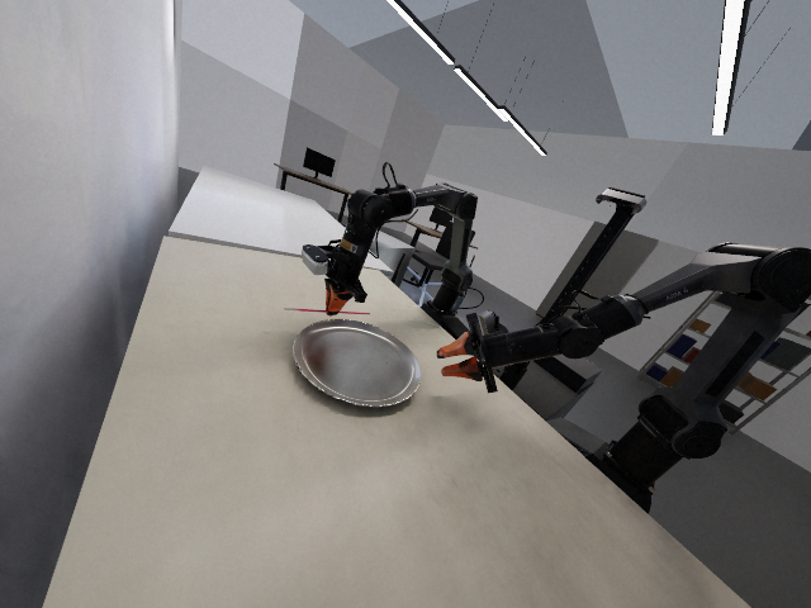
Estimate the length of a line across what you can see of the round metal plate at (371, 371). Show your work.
Physical size ≈ 25.8 cm
Edge pixels: (294, 342), (419, 383)
Size in the image = √((419 − 294)² + (383 − 342)²) = 132 px
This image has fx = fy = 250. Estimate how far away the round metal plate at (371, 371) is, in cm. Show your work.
Distance = focal length × physical size ÷ size in the image = 250 × 25.8 ÷ 132 = 48.9 cm
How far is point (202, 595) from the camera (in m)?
0.194
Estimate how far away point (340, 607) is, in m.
0.215
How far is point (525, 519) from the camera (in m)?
0.346
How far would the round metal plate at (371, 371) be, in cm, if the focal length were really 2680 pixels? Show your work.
Distance = focal length × physical size ÷ size in the image = 2680 × 25.8 ÷ 132 = 523.8 cm
